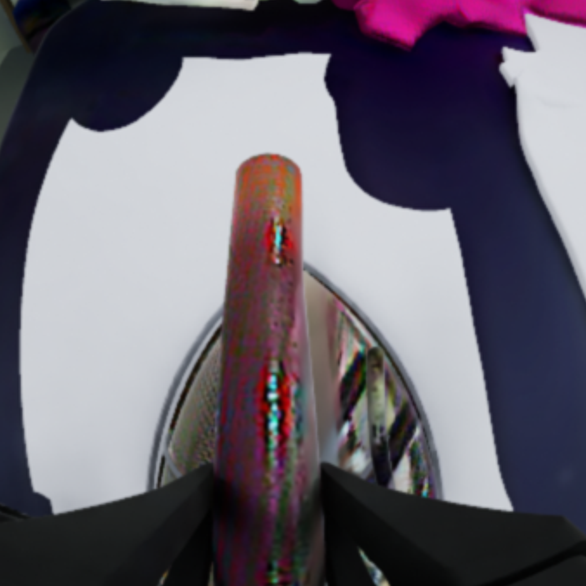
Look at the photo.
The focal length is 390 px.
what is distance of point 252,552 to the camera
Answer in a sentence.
The depth of point 252,552 is 7.5 cm.
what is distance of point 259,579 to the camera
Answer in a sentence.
The depth of point 259,579 is 7.2 cm.
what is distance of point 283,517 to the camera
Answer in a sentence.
The depth of point 283,517 is 7.9 cm.
